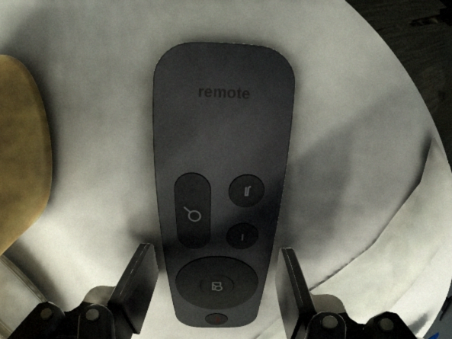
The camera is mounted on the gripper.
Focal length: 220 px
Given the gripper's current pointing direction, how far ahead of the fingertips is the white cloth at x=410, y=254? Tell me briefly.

0.7 centimetres more.

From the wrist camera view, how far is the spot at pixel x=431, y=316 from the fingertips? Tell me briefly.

Close to 40.9 centimetres.

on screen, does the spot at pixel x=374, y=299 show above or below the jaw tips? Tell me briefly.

The spot at pixel x=374, y=299 appears below the jaw tips in the shot.

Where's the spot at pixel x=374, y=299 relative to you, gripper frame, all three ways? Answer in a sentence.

Move 12.1 centimetres to the right, 6.2 centimetres down and 0.6 centimetres forward.

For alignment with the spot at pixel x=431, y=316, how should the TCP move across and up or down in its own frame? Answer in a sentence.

To line the gripper up with the spot at pixel x=431, y=316 in its own frame, it should move 34.7 centimetres to the right and 21.5 centimetres down.

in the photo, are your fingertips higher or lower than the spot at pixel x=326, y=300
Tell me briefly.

In the photo, the fingertips appear higher than the spot at pixel x=326, y=300.

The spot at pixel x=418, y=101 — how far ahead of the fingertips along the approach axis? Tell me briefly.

Looks like 0.5 centimetres.

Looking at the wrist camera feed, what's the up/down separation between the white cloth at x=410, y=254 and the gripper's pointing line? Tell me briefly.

A correction of 2.0 centimetres down.

